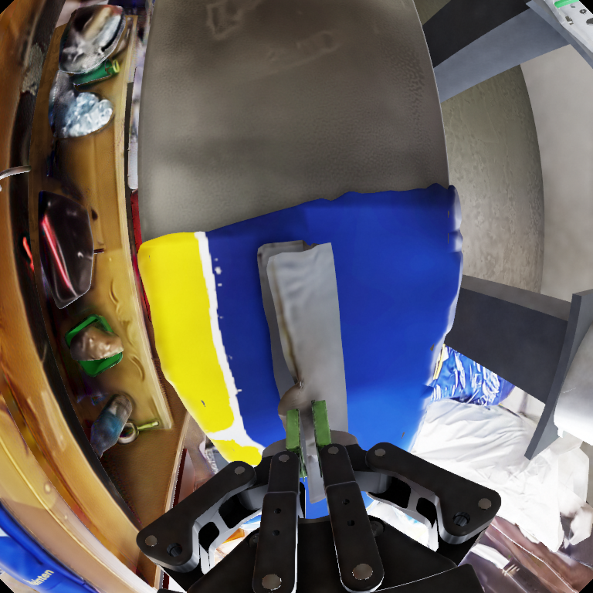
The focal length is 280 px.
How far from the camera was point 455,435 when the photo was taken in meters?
1.114

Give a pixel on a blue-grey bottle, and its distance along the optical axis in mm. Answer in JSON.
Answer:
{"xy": [106, 428], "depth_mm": 429}

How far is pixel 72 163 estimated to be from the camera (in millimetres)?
422

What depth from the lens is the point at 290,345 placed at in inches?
5.56

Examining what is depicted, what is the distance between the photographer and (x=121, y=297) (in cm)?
50.9

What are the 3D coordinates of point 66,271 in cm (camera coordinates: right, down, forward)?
(-39.4, -4.3, 37.1)

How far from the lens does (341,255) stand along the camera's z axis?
0.793 feet

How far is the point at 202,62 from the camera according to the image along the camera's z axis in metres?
0.180

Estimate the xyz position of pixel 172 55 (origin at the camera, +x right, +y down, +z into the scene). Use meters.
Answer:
(-0.112, -0.218, 0.172)

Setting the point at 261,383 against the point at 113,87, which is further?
the point at 113,87

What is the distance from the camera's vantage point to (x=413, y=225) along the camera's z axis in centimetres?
24.9

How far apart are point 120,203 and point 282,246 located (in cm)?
44.8

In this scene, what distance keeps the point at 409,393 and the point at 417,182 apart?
0.227 meters

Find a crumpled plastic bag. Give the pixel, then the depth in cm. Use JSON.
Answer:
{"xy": [76, 116], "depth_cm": 38.3}

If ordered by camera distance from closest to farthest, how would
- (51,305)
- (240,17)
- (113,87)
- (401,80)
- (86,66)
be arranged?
(240,17), (401,80), (86,66), (113,87), (51,305)

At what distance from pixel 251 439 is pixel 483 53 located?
2.212ft

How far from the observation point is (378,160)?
0.230 metres

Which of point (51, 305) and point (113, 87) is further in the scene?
point (51, 305)

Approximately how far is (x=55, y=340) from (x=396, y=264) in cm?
71.7

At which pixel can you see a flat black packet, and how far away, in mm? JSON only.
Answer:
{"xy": [72, 269], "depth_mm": 380}
